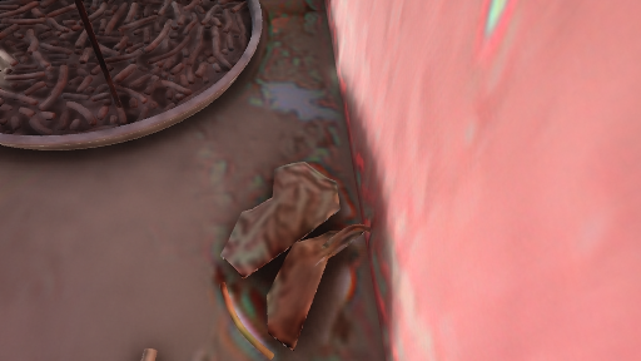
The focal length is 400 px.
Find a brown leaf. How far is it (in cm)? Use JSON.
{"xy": [284, 214], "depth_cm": 14.3}
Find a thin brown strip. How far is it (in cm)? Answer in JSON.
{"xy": [107, 74], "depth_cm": 15.5}
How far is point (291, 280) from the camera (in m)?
0.126
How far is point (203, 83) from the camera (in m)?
0.178
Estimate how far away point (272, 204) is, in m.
0.146
